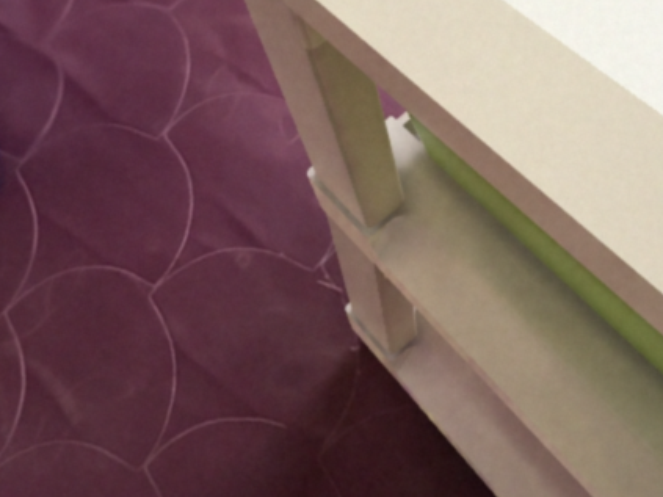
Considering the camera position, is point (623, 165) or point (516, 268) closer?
point (623, 165)

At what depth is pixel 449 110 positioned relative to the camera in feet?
0.621

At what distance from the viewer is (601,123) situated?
0.558ft

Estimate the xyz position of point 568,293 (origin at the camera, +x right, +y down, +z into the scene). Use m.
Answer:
(0.088, 0.017, 0.343)

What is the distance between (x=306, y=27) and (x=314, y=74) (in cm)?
2.4

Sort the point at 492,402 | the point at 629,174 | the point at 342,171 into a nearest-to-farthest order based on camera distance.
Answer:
the point at 629,174 < the point at 342,171 < the point at 492,402

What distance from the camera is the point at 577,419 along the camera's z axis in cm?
33.0

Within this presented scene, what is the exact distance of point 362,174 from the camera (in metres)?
0.333

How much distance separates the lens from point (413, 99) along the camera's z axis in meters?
0.202

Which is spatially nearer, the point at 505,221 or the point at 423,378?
the point at 505,221

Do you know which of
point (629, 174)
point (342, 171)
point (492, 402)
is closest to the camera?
point (629, 174)

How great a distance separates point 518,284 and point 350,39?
0.540 ft

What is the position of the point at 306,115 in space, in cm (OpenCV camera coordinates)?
(-0.9, -4.7, 31.9)

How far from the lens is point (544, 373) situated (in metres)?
0.337

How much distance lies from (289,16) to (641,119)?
0.116 metres

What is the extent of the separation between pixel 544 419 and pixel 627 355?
3.8 centimetres

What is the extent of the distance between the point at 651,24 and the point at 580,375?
182 mm

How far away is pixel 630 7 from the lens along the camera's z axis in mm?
175

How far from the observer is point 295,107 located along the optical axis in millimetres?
325

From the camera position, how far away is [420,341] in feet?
1.708

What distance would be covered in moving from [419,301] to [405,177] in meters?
0.051

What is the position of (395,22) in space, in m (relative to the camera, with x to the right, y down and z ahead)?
(0.014, -0.049, 0.198)
